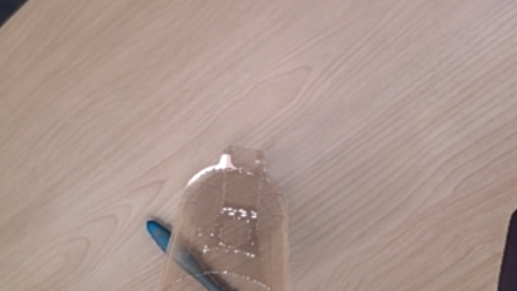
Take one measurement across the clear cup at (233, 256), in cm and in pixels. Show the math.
True size ≈ 7.2 cm
Opposite edges: (164, 256), (289, 256)
Size in the image = 289 − 164 = 125 px
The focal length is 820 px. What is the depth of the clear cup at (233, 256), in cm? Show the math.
Depth = focal length × true size / size in the image = 820 × 7.2 / 125 = 47.2 cm
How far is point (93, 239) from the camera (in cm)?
56.0
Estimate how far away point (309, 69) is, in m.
0.48
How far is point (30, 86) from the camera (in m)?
0.50
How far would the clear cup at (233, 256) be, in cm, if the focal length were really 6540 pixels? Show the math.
Depth = focal length × true size / size in the image = 6540 × 7.2 / 125 = 376.7 cm
